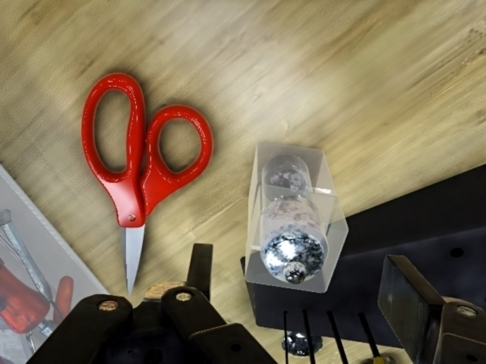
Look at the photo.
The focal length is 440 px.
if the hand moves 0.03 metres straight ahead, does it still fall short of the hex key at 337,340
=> Yes.
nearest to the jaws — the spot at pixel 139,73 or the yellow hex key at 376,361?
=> The yellow hex key at 376,361.
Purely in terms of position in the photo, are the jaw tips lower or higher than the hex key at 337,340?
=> Higher.
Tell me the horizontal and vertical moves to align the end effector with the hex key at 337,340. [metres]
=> Right 0.038 metres / down 0.083 metres.
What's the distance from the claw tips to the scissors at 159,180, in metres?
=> ~0.115 metres.
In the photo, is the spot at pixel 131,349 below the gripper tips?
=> Yes.
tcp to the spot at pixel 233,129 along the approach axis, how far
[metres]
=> ~0.093 metres.
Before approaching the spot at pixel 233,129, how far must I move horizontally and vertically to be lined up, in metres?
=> Left 0.023 metres / up 0.040 metres.
